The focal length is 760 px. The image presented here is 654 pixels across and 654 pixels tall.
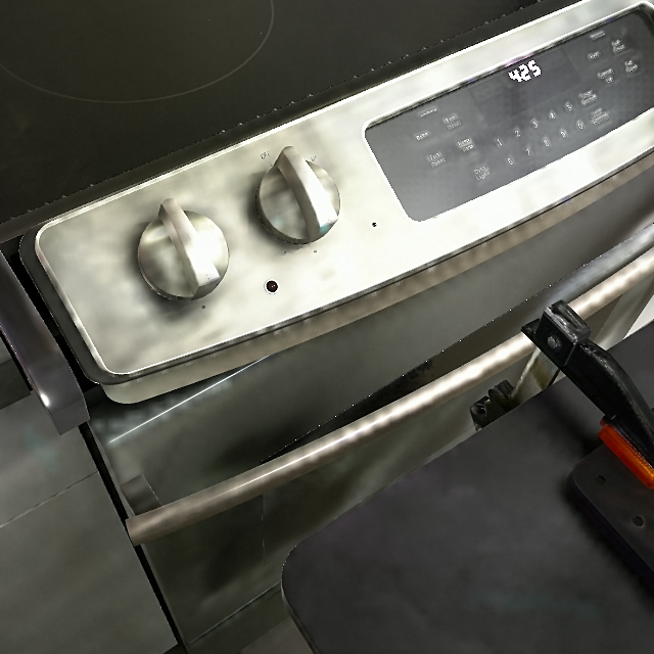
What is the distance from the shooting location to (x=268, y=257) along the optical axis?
46.2 centimetres

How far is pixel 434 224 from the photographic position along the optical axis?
1.652 ft

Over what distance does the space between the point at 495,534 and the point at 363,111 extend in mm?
280

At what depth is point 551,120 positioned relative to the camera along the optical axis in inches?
21.99

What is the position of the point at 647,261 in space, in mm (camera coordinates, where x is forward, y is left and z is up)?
(655, -275, 57)

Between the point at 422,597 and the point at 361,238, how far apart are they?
0.733 feet

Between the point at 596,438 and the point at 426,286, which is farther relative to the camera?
the point at 426,286

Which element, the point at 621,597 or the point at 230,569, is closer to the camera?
the point at 621,597

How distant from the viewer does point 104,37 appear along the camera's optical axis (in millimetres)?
528

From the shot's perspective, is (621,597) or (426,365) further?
(426,365)

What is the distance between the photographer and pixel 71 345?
1.378ft

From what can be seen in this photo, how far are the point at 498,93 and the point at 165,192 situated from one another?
0.256 metres

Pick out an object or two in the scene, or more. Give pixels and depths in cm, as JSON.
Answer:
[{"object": "stove knob", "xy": [311, 205], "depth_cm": 43.8}]

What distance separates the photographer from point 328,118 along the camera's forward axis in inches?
19.40

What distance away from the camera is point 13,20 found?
533mm

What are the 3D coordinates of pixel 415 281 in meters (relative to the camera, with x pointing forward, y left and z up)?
(0.513, -0.059, 0.031)

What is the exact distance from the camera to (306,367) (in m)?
0.559

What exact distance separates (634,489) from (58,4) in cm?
49.4
